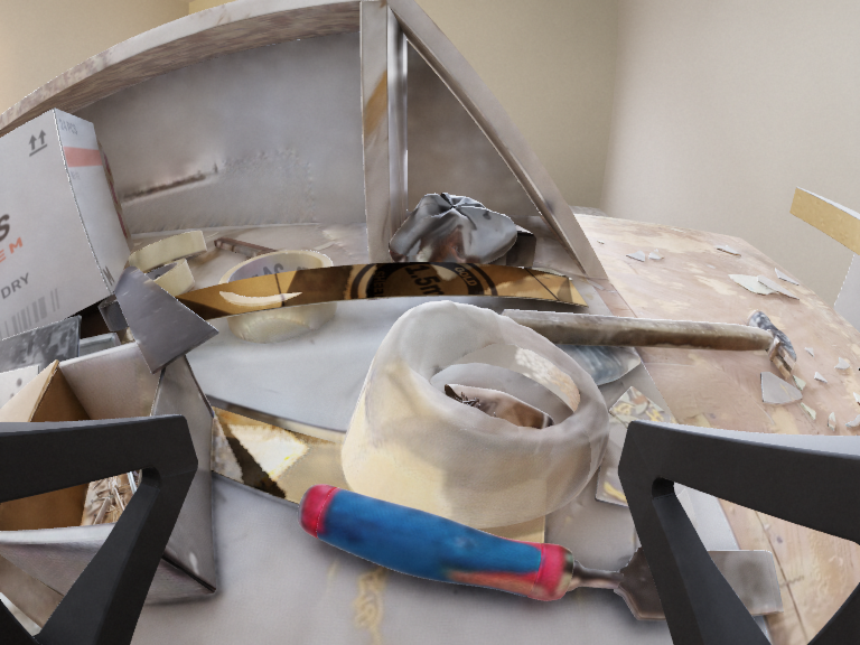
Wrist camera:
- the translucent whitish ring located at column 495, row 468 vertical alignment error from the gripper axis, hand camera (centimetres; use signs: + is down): +4.9
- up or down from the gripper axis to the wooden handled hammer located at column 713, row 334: down
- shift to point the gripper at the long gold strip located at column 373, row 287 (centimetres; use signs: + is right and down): (-3.7, -0.2)
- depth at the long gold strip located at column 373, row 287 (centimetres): 28.7
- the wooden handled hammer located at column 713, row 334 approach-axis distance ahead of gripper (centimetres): 18.0
